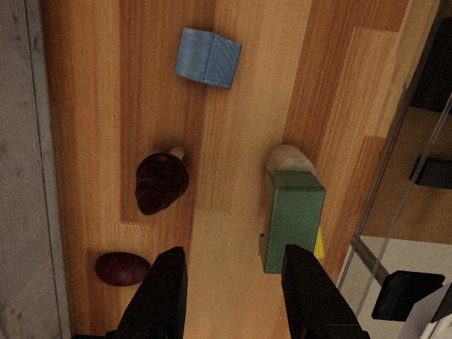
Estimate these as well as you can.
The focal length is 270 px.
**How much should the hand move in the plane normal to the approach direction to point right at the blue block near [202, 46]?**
Shift 18 millimeters left and 80 millimeters up.

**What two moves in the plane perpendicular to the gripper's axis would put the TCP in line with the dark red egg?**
You'd go 104 millimeters left and 88 millimeters down.

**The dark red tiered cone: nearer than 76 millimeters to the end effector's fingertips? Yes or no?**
Yes.

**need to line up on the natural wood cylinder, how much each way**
Correction is 33 millimeters right and 13 millimeters up.

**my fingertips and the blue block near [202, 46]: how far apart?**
It measures 123 millimeters.

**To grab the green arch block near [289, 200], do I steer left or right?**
My answer: right.

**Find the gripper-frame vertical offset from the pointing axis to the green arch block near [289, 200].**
Looks like 6 millimeters up.

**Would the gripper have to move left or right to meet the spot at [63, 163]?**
Easy: left.

